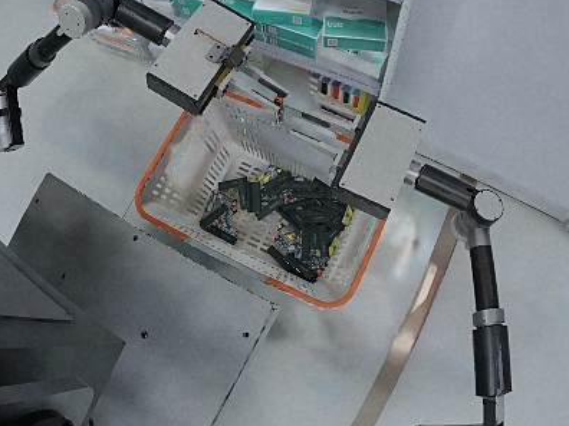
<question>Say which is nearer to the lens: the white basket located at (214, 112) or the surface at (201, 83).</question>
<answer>the surface at (201, 83)</answer>
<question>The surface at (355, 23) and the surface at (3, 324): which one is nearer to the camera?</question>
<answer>the surface at (3, 324)</answer>
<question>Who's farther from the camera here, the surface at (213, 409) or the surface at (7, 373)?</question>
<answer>the surface at (213, 409)</answer>
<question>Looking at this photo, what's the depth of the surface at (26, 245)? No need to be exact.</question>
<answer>0.63 m</answer>
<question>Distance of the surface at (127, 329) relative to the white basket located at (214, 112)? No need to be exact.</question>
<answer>0.55 m</answer>
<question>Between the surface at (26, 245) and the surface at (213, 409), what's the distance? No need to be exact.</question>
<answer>0.45 m</answer>
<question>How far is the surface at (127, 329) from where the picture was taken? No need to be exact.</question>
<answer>0.58 m</answer>
